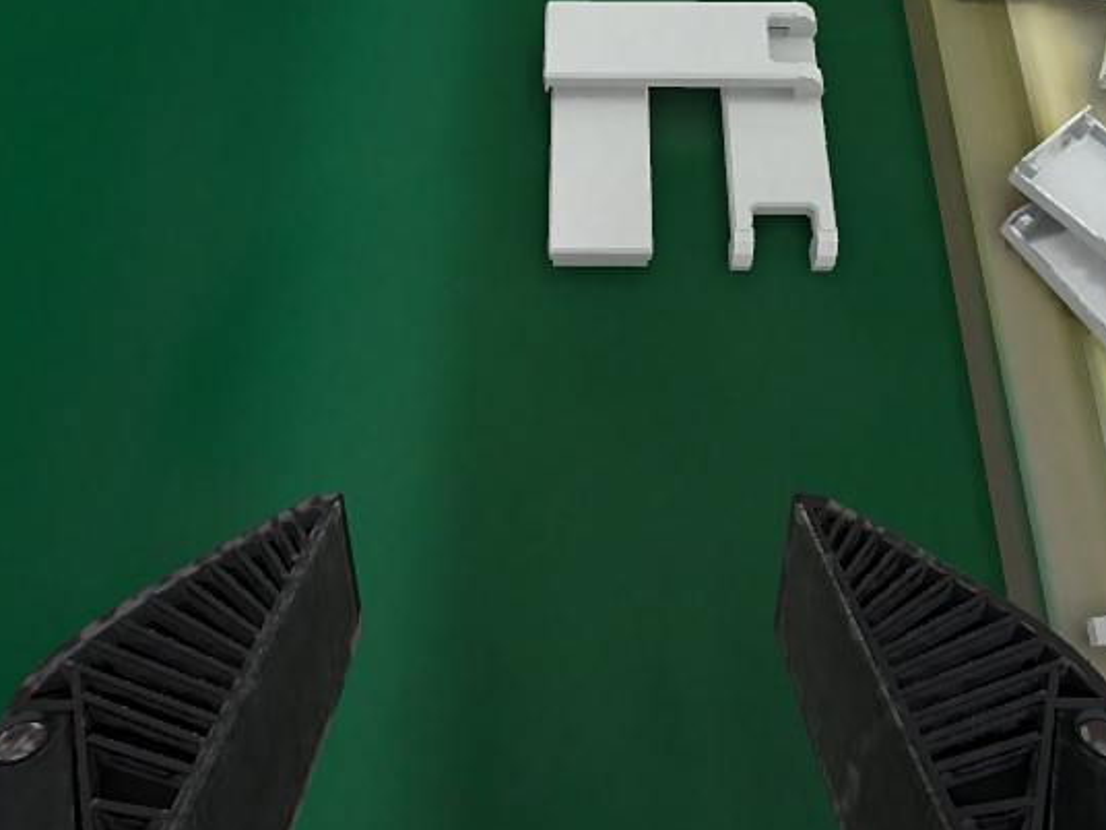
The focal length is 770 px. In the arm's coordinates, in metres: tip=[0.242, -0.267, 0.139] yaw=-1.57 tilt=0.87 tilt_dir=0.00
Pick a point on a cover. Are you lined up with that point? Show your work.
Cover: pixel (587, 48)
Going straight down, the gripper lands at: (574, 628)
Gap right in the picture ~ 0.005 m
Gap up in the picture ~ 0.215 m
Picture right, in the arm's axes = (cos(yaw), sin(yaw)) = (cos(-1.57), sin(-1.57)) = (0.001, -1.000)
Picture up, in the arm's axes = (-sin(yaw), cos(yaw)) = (1.000, 0.001)
Move = gap right * picture right + gap up * picture up = 0.005 * (0.001, -1.000) + 0.215 * (1.000, 0.001) = (0.215, -0.005) m
Goal = tip + move = (0.242, -0.267) + (0.215, -0.005) = (0.457, -0.272) m
Distance to move = sqrt(0.215**2 + (-0.005)**2) = 0.215 m
Lined up (within 0.02 m)? 0.215 >= 0.02, so no
